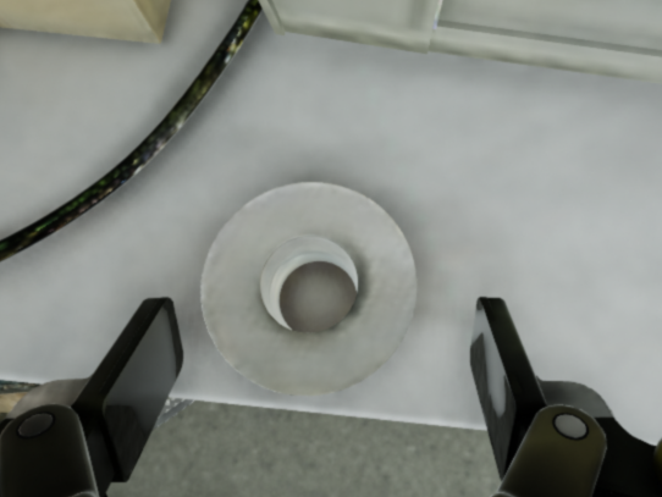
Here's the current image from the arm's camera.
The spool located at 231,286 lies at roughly 123 mm from the camera.
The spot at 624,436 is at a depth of 88 mm.
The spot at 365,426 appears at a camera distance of 1142 mm.
